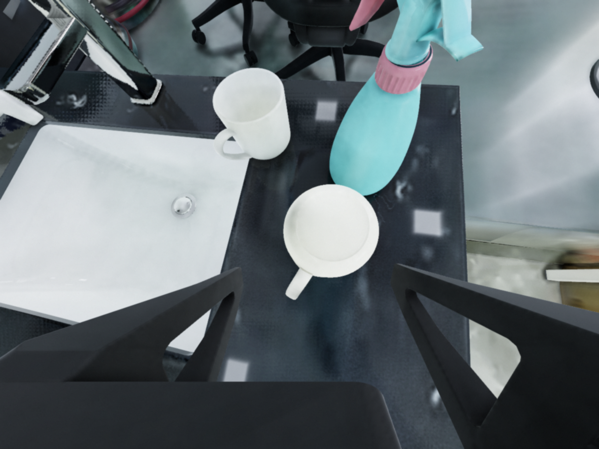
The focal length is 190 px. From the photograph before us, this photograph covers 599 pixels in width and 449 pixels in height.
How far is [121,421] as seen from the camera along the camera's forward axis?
0.087 ft

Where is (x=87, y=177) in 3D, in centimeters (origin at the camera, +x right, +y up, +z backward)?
(-46.2, 10.2, -40.7)

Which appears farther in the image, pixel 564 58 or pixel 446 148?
pixel 564 58

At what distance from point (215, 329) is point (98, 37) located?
39.1 centimetres

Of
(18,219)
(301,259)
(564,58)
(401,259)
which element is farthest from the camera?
(564,58)

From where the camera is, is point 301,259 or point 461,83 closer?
point 301,259

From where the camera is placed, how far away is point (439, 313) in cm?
20.6

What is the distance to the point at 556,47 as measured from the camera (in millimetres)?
892

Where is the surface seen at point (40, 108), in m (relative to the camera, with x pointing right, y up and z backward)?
(-0.479, 0.214, -0.345)

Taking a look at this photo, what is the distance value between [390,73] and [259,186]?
0.190m

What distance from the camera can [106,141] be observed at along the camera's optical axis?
374 mm

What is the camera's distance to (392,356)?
0.657 feet

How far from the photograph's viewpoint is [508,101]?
2.780 feet

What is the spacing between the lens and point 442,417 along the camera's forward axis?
184mm

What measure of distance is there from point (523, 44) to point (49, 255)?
6.321 ft

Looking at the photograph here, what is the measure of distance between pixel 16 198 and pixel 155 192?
0.198 m

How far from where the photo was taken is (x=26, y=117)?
323mm
